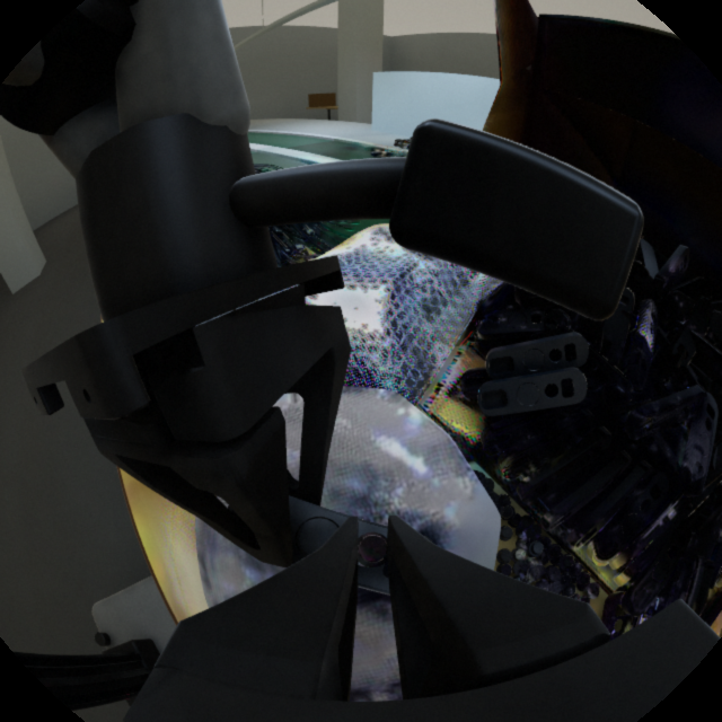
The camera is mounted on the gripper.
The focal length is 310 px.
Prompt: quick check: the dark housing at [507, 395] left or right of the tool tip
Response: right

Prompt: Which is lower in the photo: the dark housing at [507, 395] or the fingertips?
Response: the fingertips

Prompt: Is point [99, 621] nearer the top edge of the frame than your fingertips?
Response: no

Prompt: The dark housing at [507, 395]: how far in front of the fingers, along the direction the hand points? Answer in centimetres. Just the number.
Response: 14

